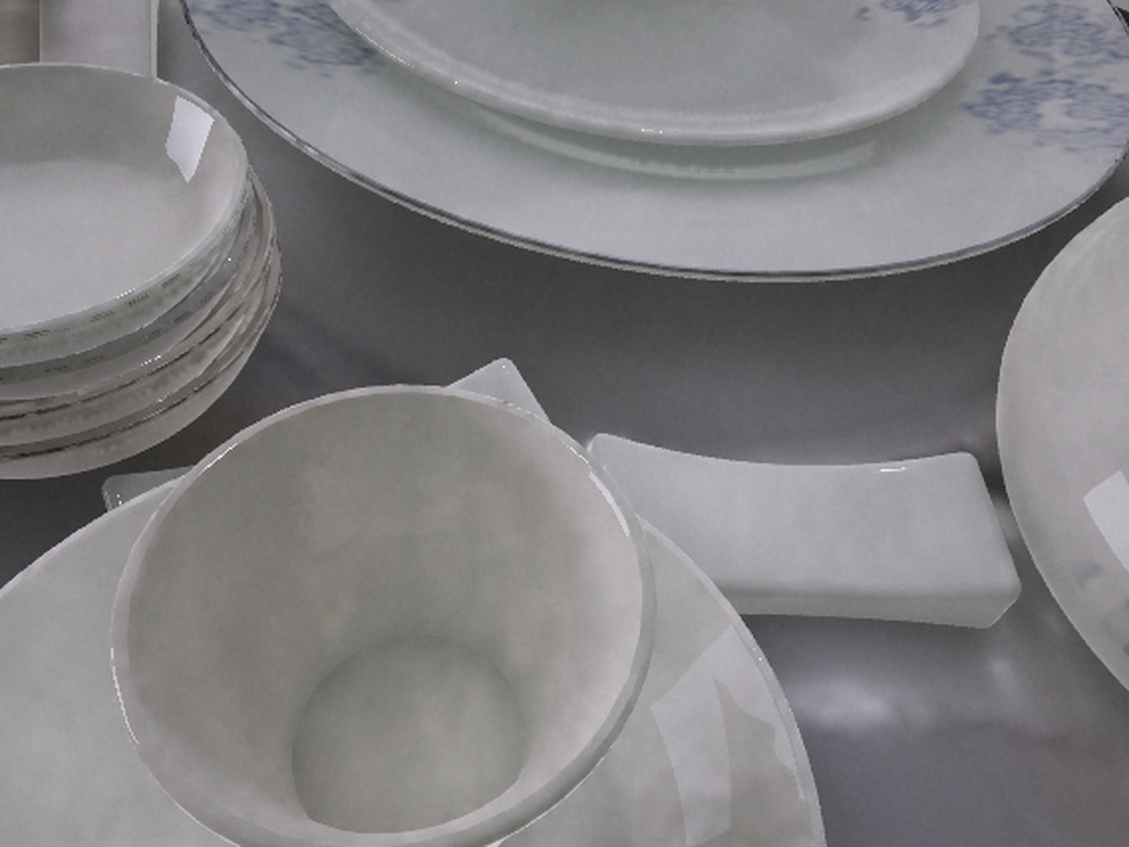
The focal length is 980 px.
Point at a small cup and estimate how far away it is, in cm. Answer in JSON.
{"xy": [317, 623], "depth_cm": 14.1}
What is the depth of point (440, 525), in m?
0.139
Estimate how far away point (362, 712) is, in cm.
14.6
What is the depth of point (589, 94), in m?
0.253
